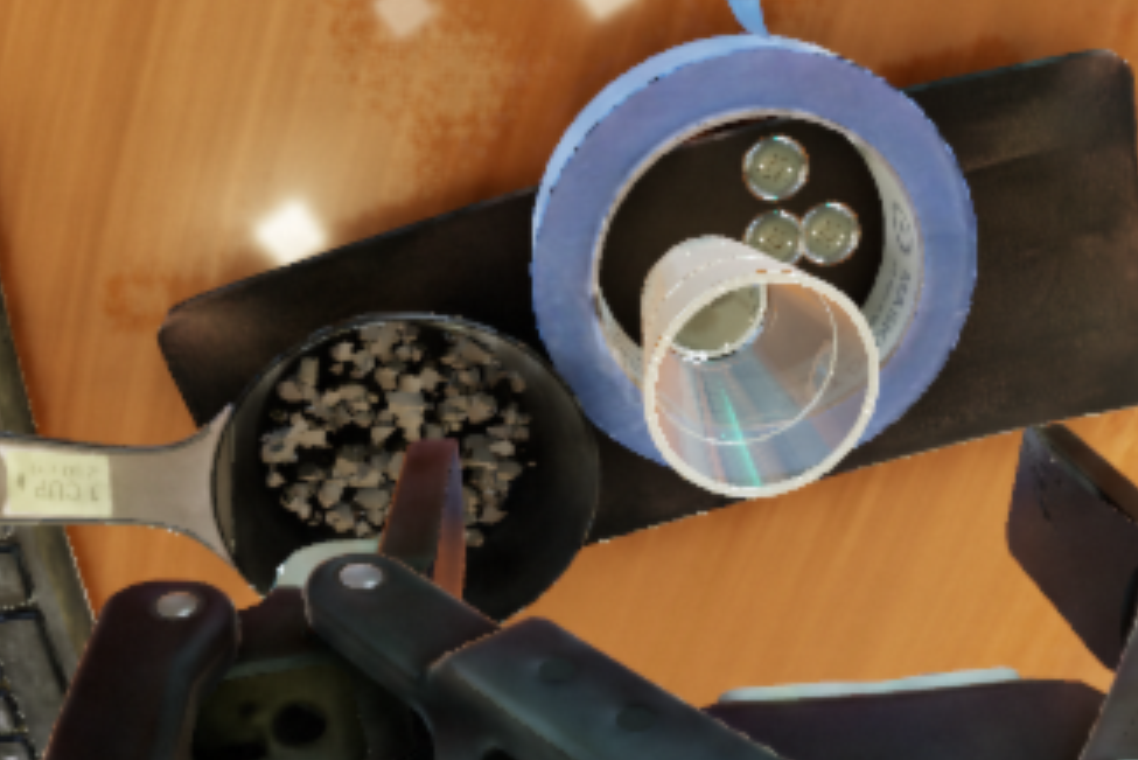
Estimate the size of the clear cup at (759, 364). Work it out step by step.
Real size ≈ 5.3 cm
Opposite edges: (759, 253), (759, 497)
Size in pixels = 497 - 253 = 244 px
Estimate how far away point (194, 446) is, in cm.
22.7
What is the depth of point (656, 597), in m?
0.32
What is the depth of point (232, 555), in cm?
23.3
